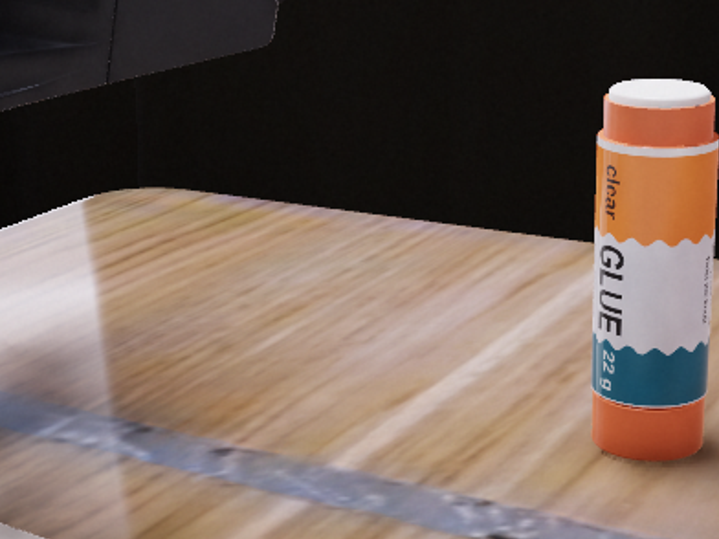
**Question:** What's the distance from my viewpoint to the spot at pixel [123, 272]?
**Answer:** It's 54.3 cm away.

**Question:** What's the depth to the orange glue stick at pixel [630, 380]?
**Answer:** Approximately 38.2 cm.

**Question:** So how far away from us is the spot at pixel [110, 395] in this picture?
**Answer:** It's 43.5 cm away.

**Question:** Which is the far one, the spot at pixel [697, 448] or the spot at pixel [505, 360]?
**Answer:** It's the spot at pixel [505, 360].

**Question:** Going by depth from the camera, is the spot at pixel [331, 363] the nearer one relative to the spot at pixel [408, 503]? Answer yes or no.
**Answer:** No.

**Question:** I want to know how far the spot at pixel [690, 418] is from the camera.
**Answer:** 38.7 cm, roughly.

